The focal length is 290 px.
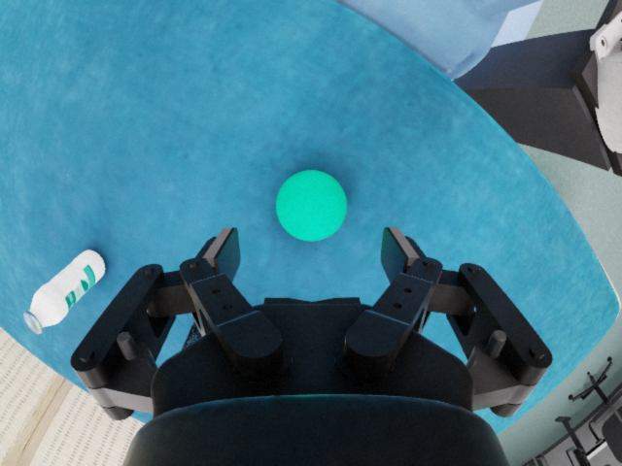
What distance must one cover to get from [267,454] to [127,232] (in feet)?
0.982

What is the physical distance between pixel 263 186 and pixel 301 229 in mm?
64

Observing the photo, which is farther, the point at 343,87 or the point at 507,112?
the point at 507,112

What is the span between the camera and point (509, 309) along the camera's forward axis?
3.07 inches

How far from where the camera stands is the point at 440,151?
0.232 meters

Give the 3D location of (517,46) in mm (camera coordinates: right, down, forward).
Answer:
(362, -328, 338)

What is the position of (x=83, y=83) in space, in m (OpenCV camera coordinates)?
(-0.222, -0.146, 0.192)

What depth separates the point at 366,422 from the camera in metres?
0.026

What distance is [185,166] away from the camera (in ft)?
0.764

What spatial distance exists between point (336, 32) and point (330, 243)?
185mm

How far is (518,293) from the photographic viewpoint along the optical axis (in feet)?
0.988

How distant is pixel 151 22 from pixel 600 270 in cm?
66.6

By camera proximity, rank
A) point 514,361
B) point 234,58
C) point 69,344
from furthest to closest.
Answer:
point 69,344 → point 234,58 → point 514,361

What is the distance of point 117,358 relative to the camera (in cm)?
6.5

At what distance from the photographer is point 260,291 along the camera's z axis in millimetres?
286

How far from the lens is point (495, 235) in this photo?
26.6 centimetres

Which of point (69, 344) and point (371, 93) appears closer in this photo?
point (371, 93)
